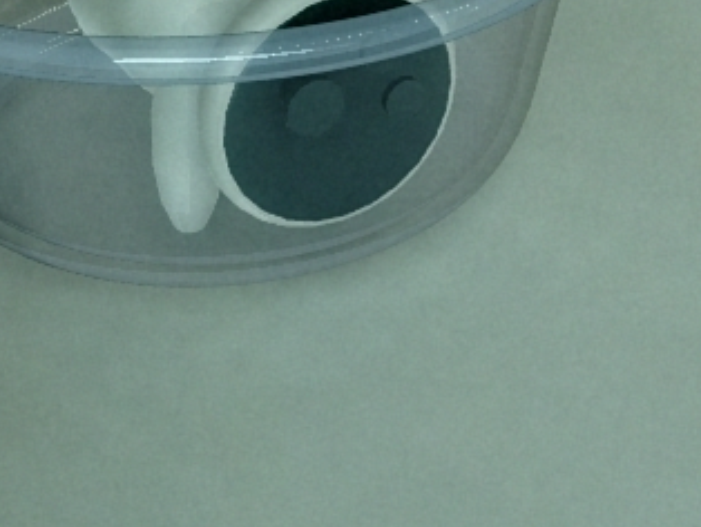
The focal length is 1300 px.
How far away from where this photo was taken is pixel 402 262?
0.266 metres

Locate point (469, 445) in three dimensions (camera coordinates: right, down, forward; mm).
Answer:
(20, 30, 225)

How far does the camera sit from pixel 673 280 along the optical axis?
26.1 centimetres

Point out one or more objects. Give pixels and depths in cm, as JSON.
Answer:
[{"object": "clear container", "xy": [83, 130], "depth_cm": 21.9}]

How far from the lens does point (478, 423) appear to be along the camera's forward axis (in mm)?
229

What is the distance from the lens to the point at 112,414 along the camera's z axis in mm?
231

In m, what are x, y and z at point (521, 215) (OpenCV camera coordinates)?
(0.037, -0.011, 0.280)

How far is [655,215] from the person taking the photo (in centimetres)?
27.9

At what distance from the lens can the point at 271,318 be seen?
0.252 meters

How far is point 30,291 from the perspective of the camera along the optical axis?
0.260 m

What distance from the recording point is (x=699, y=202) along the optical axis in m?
0.283
